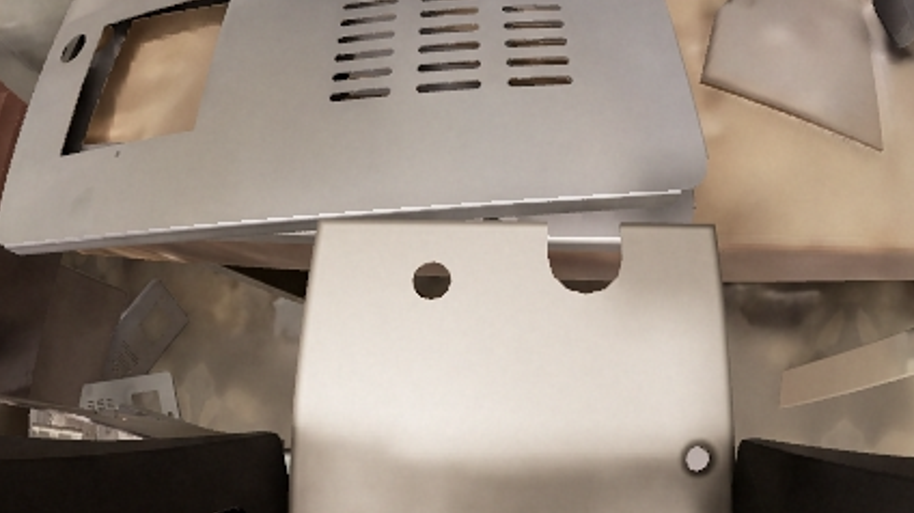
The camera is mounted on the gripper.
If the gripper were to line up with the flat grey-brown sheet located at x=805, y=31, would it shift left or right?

Right

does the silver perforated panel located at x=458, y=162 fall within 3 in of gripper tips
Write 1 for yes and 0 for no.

0

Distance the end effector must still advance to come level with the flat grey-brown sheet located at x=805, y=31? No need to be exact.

5 in

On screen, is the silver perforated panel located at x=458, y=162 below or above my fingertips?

Above

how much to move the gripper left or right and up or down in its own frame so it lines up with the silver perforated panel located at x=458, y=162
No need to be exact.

1 in to the left, then 2 in up

